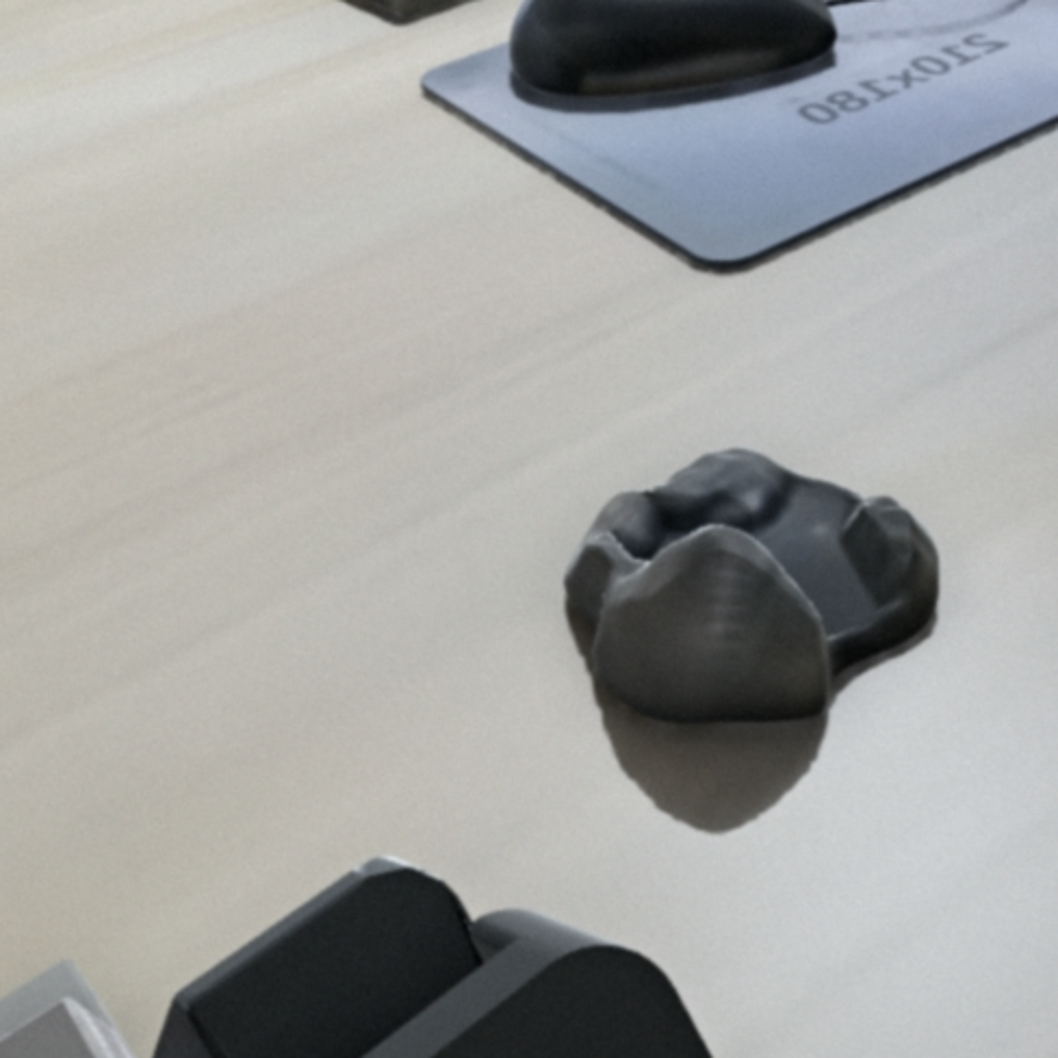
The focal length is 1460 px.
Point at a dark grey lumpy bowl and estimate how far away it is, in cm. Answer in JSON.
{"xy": [766, 584], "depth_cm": 23.1}
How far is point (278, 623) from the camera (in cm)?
28.0
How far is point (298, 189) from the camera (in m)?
0.434
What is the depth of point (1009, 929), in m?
0.209
